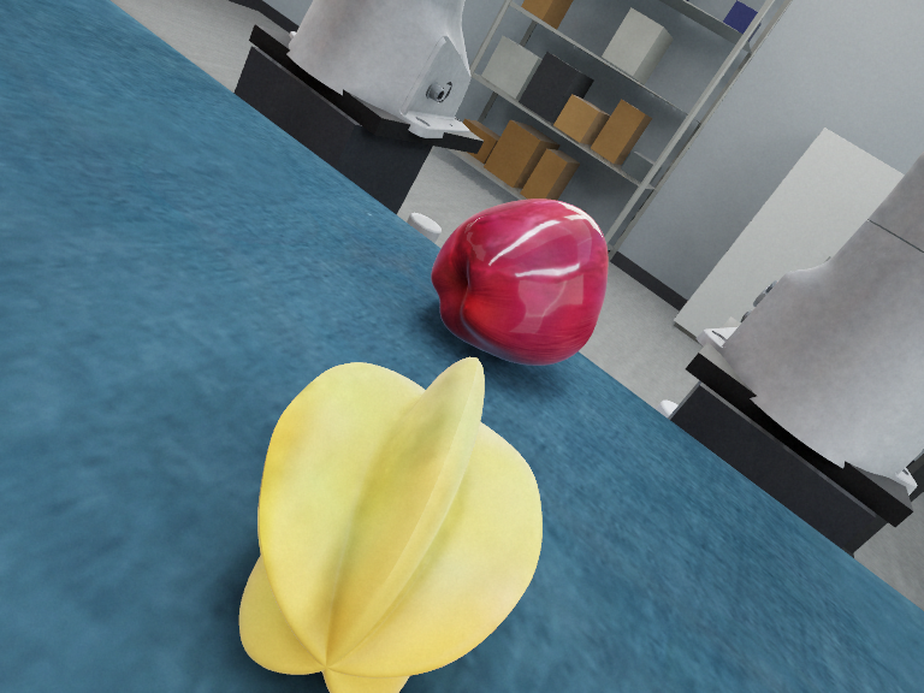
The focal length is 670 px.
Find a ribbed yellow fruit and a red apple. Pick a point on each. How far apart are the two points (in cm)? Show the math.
Ribbed yellow fruit: at (348, 497), depth ≈ 13.9 cm
Red apple: at (520, 286), depth ≈ 28.8 cm
Gap in the image plane ≈ 7.5 cm
Depth gap = 28.8 - 13.9 = 14.9 cm
Distance = sqrt(gap in the image plane^2 + depth gap^2) = sqrt(7.5^2 + 14.9^2) = 16.7 cm
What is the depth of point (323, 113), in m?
0.595
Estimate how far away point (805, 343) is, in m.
0.463
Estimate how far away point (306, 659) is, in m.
0.124
